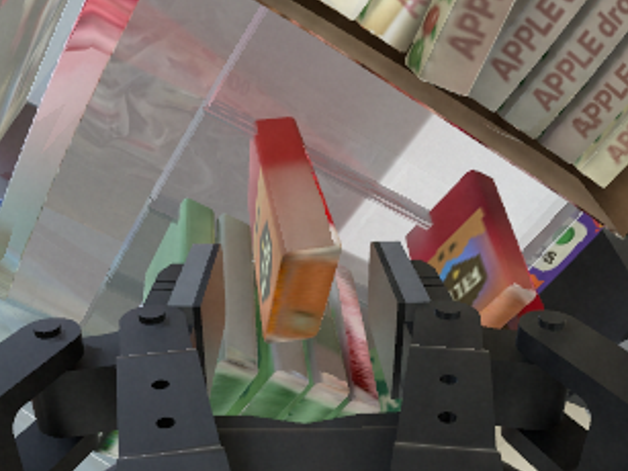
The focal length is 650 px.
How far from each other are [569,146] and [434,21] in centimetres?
7.1

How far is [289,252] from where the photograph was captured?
0.161m

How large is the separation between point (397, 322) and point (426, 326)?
0.043 feet

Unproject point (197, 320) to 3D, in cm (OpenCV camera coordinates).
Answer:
(-2.2, 1.6, 12.2)

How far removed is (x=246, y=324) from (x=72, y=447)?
95 millimetres

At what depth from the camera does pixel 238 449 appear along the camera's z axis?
81mm

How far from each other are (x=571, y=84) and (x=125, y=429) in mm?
174

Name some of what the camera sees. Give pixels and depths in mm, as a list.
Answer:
- white candy box (571,46): 185 mm
- red orange candy box (277,222): 170 mm

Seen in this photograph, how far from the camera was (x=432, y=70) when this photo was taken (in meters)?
0.173

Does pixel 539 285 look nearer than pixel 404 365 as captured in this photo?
No

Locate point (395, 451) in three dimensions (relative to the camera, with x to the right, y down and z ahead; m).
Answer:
(0.009, 0.024, 0.068)

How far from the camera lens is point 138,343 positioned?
105 mm

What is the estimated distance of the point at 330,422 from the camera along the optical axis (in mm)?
89

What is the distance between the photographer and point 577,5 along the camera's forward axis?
0.177 metres

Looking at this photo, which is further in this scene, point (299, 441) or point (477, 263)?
point (477, 263)

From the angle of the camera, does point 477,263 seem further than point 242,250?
No

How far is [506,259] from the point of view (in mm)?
187

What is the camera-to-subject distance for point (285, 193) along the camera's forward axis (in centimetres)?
17.8
